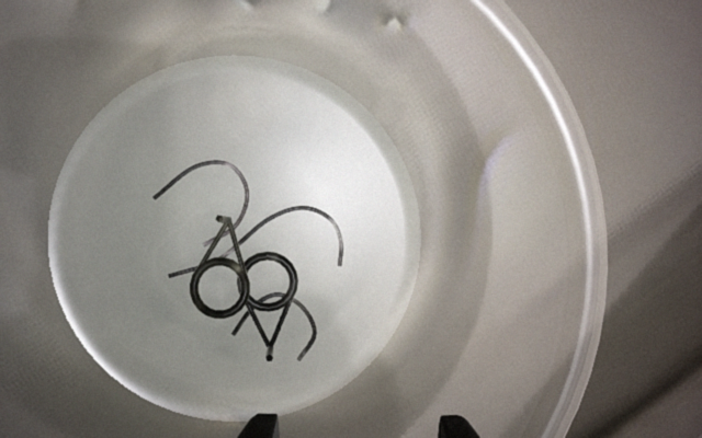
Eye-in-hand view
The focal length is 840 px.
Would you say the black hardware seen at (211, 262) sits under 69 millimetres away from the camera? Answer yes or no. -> no
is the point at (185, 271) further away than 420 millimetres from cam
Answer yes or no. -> no
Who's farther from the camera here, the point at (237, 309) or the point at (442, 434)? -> the point at (237, 309)
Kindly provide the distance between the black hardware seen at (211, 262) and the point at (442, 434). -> approximately 77 millimetres
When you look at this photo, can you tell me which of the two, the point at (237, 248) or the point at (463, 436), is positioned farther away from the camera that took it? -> the point at (237, 248)
